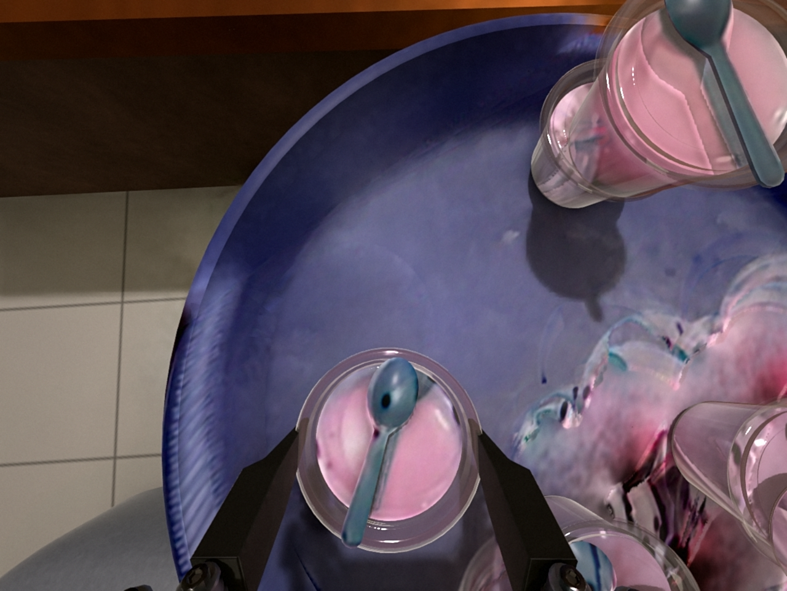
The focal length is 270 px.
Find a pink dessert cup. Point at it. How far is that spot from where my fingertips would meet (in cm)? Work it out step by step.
Where the fingertips would meet: pixel (388, 415), depth ~ 13.5 cm
Pink dessert cup: pixel (395, 416), depth ~ 11.2 cm
Ahead = object depth - fingertip depth = 11.2 - 13.5 = -2.3 cm
Right of the fingertips ~ 0.3 cm
Down from the fingertips ~ -1.0 cm
Distance = sqrt(ahead**2 + right**2 + down**2) = sqrt((-2.3)**2 + 0.3**2 + (-1.0)**2) = 2.5 cm
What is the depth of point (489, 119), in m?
0.182
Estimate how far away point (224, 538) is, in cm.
7.5
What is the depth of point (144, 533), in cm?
38.5
